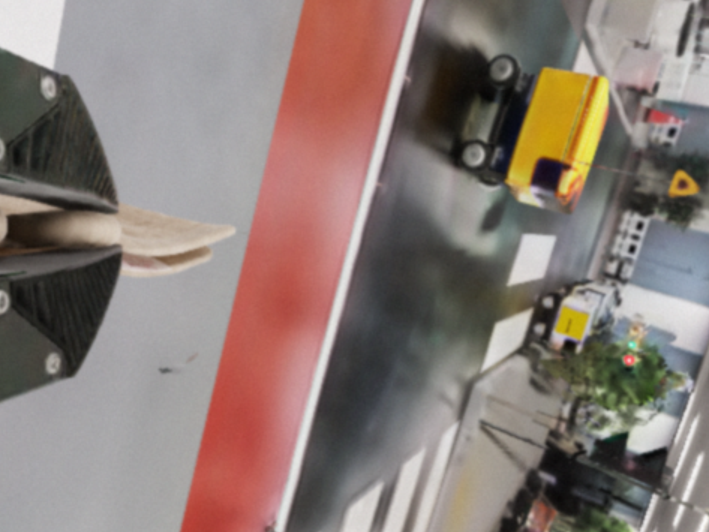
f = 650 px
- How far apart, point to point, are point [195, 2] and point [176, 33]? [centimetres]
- 10.9 centimetres.
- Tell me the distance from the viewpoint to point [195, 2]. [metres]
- 1.800 metres.
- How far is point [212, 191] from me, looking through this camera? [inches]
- 82.3 inches.
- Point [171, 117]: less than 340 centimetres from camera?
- Yes.
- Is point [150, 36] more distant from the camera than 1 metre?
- Yes.
